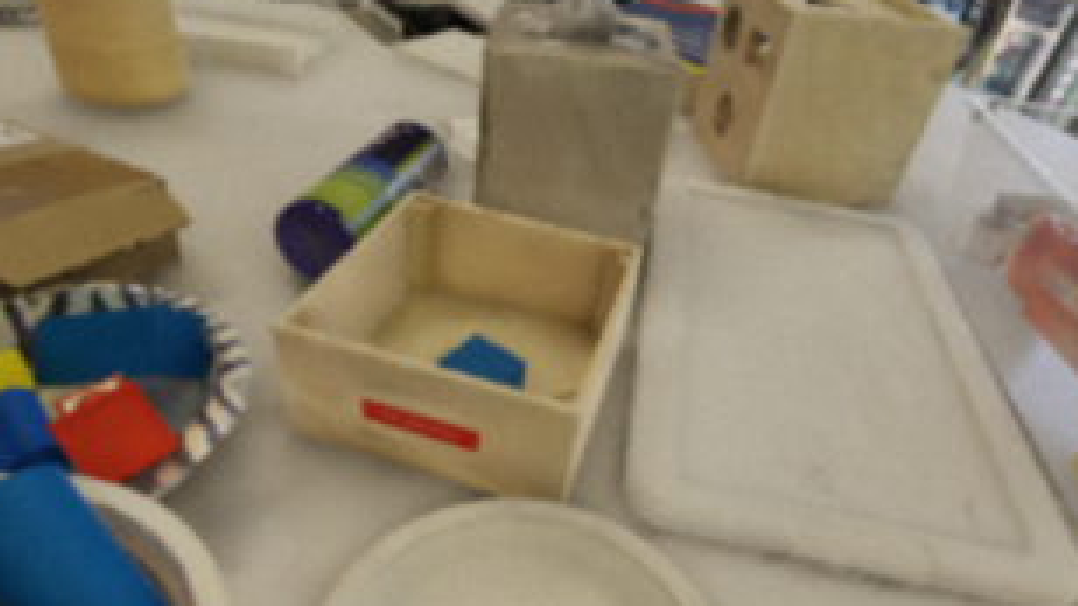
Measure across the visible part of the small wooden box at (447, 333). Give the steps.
Actual span ≈ 13.4 cm
Endpoints: (308, 290), (604, 383)
Span in pixels = √((604 − 308)² + (383 − 290)²) = 310 px
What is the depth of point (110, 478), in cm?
23.7
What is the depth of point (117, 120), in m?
0.534
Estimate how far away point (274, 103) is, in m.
0.595
